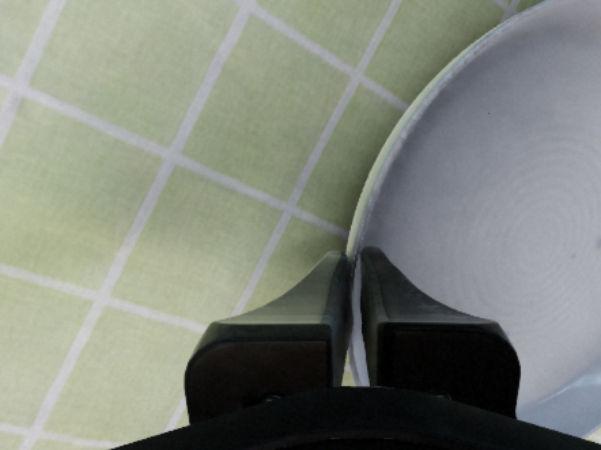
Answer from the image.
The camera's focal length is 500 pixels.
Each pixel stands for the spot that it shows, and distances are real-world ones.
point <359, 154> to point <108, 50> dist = 7.9 cm
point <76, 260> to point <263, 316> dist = 7.9 cm
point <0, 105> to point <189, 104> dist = 4.5 cm
